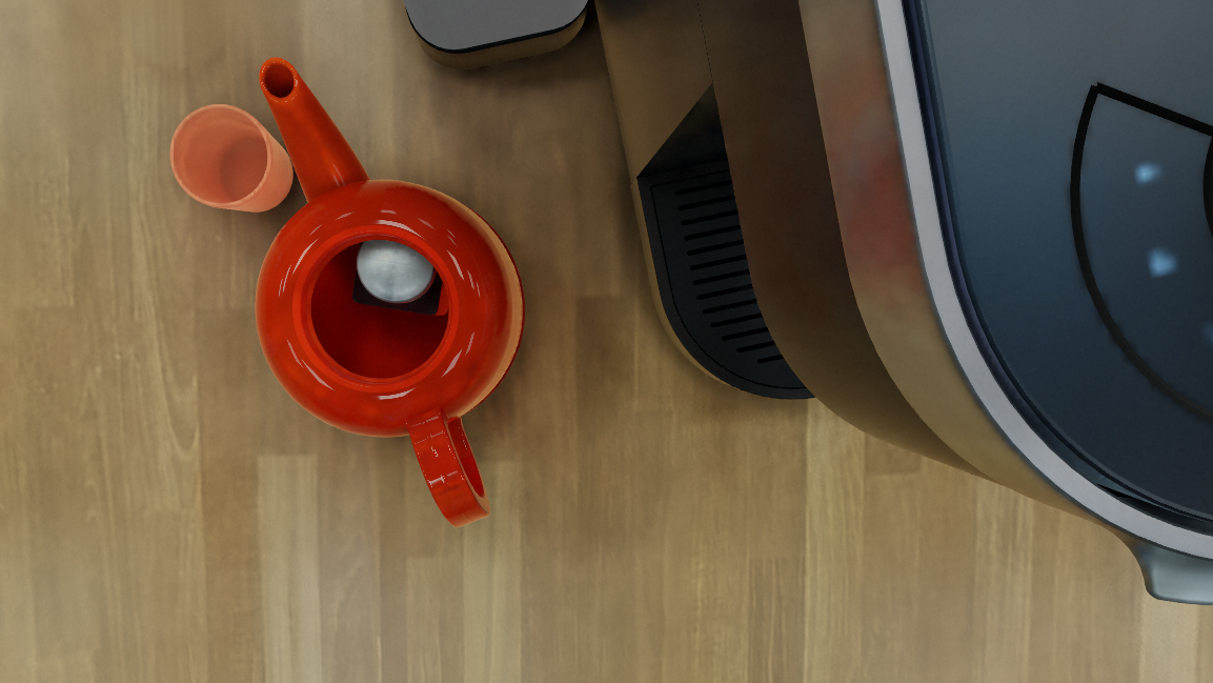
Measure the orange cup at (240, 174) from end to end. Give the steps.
Physical size ~ 5.5 cm
Opposite edges: (184, 118), (273, 207)
Size in the image = sqrt((273 - 184)**2 + (207 - 118)**2) = 126 px
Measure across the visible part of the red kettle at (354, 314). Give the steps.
Physical size ~ 9.7 cm
Opposite edges: (290, 396), (449, 196)
Size in the image = sqrt((449 - 290)**2 + (396 - 196)**2) = 256 px
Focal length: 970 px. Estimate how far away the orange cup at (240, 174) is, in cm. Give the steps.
Distance = focal length * physical size / size in the image = 970 * 5.5 / 126 = 42.3 cm
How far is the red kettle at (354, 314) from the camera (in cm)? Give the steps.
Distance = focal length * physical size / size in the image = 970 * 9.7 / 256 = 36.8 cm
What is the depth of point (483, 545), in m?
0.455
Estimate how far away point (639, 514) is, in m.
0.455
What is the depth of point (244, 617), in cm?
45.6
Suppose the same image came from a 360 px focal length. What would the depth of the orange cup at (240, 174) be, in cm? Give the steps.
Distance = focal length * physical size / size in the image = 360 * 5.5 / 126 = 15.7 cm
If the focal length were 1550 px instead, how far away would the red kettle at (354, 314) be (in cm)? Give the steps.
Distance = focal length * physical size / size in the image = 1550 * 9.7 / 256 = 58.7 cm
